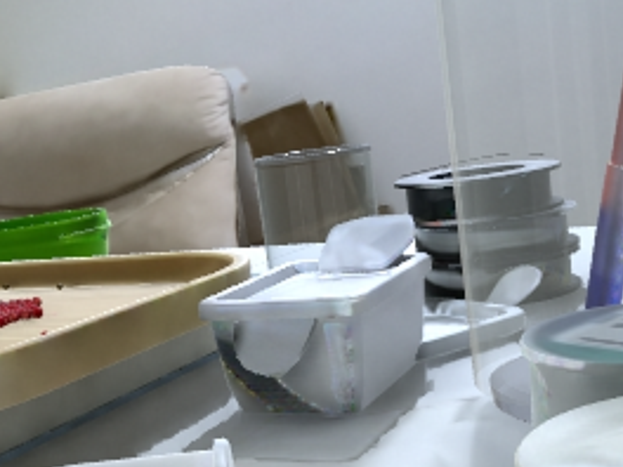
In this image, is point column 329, row 345 over 0.2 m away from the camera?

Yes.

Quick one: depth of the white plastic case at pixel column 355, row 303?

0.297 m, roughly.

Could you check which is nearer to the camera, point column 317, row 112 or point column 244, row 380?

Point column 244, row 380 is nearer.

Which of point column 182, row 458 and point column 81, row 359 is the camera farther from?

Point column 81, row 359, by depth.

What's the distance between the white plastic case at pixel column 355, row 303 and point column 1, row 277?

About 0.250 m apart.

Point column 1, row 277 further away than point column 579, row 402?

Yes.

Taking depth into account, what's the distance between point column 579, row 402 and point column 244, row 380?

Around 0.160 m, point to point.

